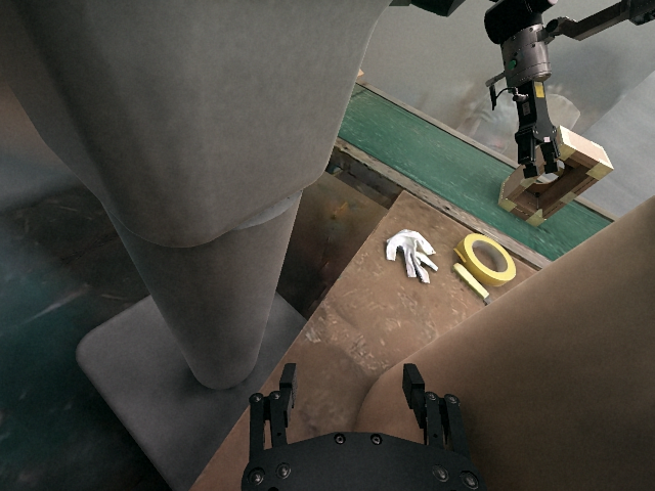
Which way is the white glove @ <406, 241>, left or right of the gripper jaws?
right

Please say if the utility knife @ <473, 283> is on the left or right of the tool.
right

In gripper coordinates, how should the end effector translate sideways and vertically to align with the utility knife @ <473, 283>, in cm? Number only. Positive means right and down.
[24.3, 5.4]

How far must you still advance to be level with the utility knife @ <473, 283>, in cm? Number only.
30.2

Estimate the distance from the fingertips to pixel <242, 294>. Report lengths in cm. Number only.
15.5

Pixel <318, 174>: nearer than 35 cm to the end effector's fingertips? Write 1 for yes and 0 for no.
1

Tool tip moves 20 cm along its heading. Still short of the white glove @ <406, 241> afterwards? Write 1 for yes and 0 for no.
1

